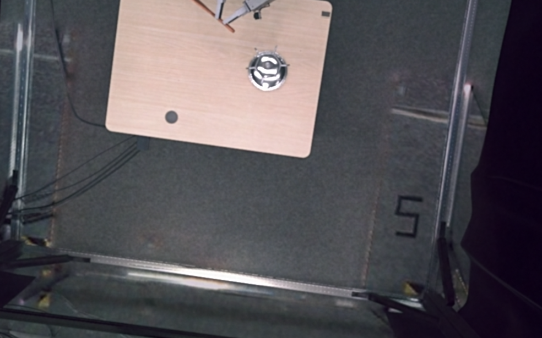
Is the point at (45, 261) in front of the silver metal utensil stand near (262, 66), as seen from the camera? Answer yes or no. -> No.
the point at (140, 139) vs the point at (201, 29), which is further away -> The point at (140, 139).
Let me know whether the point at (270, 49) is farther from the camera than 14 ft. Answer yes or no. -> No.
